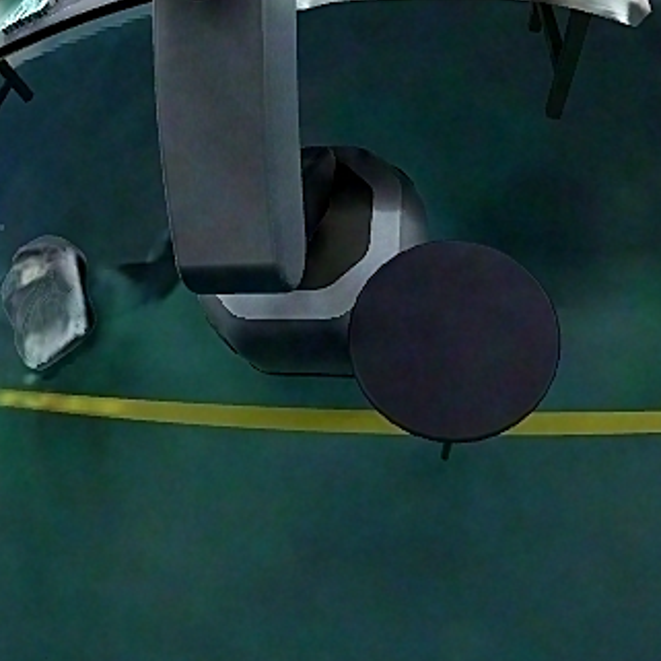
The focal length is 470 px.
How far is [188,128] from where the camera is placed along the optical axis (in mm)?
574

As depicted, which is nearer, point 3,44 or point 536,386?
point 536,386

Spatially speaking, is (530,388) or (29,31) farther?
(29,31)

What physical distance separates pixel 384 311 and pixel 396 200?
1.198 feet

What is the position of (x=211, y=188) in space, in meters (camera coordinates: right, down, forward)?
(-0.163, -0.188, 0.605)

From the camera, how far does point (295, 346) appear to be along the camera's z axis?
38.27 inches

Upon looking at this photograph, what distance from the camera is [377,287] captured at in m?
0.715

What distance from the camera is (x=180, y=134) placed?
22.82 inches

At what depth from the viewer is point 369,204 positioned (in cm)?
96.2

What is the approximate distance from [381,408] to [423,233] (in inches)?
19.92

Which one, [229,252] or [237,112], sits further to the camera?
[229,252]

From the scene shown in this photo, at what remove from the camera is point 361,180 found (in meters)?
0.988

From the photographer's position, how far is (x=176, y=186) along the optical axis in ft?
2.010

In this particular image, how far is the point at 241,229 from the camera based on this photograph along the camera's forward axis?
0.622 meters

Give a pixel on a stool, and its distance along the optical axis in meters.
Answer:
[474,320], 0.668 meters

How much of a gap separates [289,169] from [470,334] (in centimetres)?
35.0

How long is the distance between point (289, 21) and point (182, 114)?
0.194 metres

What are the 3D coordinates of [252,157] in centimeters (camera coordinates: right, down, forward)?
(-10.5, -21.9, 57.6)
